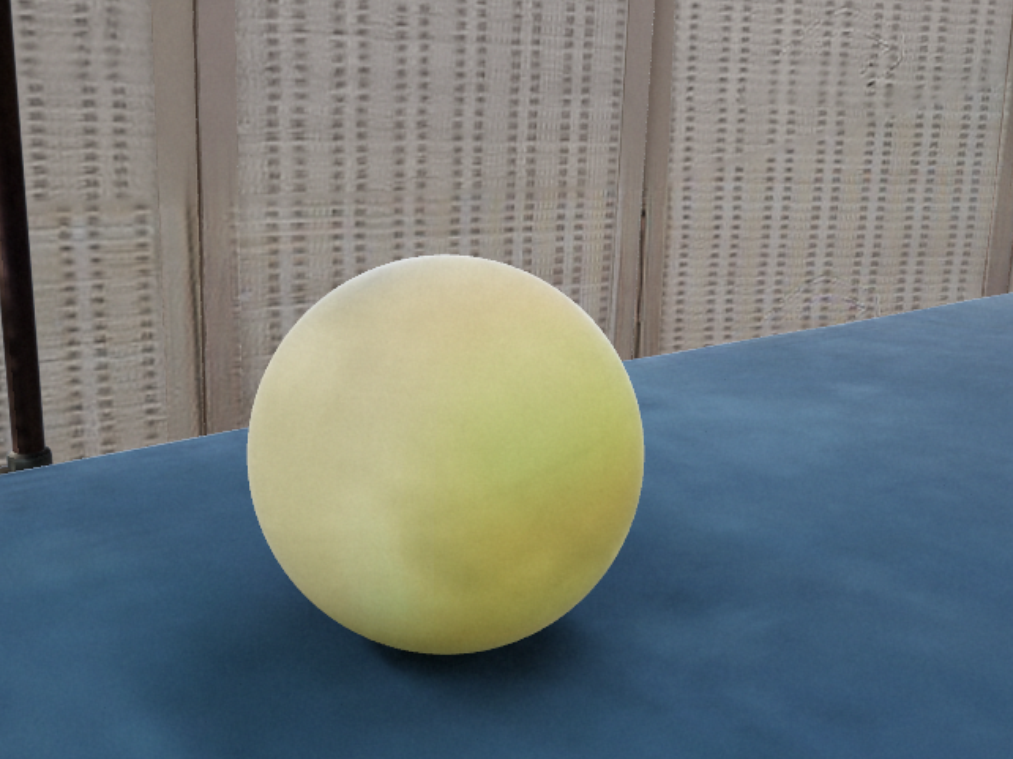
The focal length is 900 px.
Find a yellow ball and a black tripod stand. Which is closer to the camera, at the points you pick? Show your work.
Yellow ball: pixel (428, 418), depth ≈ 11.6 cm
Black tripod stand: pixel (0, 141), depth ≈ 50.8 cm
Compare the depths: 11.6 < 50.8
Answer: yellow ball
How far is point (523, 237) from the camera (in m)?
0.97
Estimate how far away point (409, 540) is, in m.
0.12
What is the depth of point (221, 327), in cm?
84.7
